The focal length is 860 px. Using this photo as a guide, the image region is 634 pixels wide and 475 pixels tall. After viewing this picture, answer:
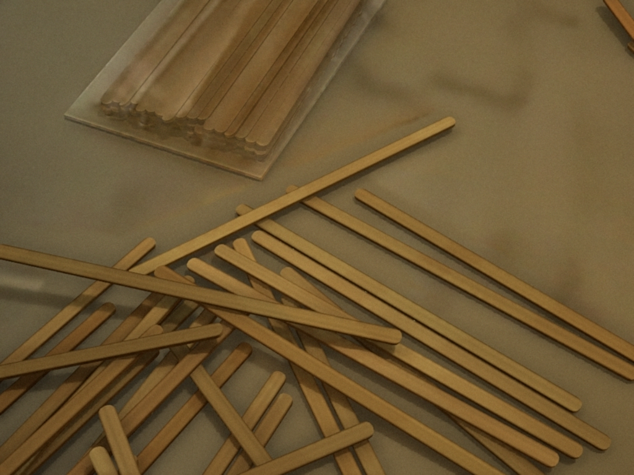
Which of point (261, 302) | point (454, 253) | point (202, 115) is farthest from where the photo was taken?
point (202, 115)

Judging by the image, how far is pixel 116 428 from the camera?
241 mm

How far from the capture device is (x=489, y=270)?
286mm

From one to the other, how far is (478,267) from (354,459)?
78 mm

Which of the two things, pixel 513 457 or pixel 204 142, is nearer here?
pixel 513 457

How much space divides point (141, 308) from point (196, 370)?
33mm

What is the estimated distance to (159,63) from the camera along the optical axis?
34.1 cm

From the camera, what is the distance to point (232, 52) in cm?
34.0

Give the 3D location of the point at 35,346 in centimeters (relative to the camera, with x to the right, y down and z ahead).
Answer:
(-9.0, 3.5, 27.8)

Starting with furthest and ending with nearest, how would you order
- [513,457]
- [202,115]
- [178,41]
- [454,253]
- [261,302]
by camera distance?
1. [178,41]
2. [202,115]
3. [454,253]
4. [261,302]
5. [513,457]

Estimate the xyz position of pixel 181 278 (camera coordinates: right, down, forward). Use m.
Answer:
(-0.043, 0.013, 0.276)

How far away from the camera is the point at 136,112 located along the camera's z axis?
0.330 m

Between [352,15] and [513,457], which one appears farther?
[352,15]

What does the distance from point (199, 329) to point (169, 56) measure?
13.1 cm

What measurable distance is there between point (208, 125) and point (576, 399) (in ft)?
0.525

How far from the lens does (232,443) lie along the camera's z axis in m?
0.255

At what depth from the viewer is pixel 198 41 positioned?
1.136 feet

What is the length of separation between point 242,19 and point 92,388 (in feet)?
0.554

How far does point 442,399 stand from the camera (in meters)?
0.257

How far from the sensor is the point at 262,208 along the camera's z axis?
30.3cm

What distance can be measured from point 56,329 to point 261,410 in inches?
2.93

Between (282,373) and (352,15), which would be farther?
(352,15)

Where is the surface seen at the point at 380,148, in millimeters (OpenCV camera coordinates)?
(23, -33, 317)
